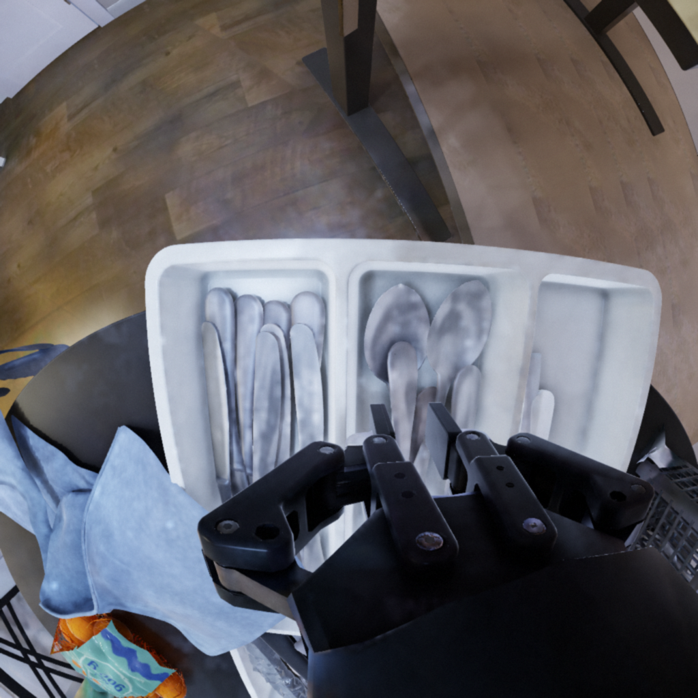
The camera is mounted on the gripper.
Between the surface at (x=274, y=150) and the spoon at (x=401, y=369), the lens is nearest to the spoon at (x=401, y=369).
Between the surface at (x=614, y=96) and the surface at (x=103, y=335), the lens is nearest to the surface at (x=103, y=335).
Between the surface at (x=197, y=5) and the surface at (x=123, y=534), the lens is nearest to the surface at (x=123, y=534).
Between the surface at (x=568, y=153) and the surface at (x=268, y=318), the lens is nearest to the surface at (x=268, y=318).
Between the spoon at (x=401, y=369) and the surface at (x=614, y=96), the distance is 53.4 inches.
The surface at (x=268, y=318) lies at a distance from the surface at (x=274, y=150) of about 33.2 inches.
The surface at (x=197, y=5) lies at a distance from the surface at (x=123, y=534) of about 56.3 inches.
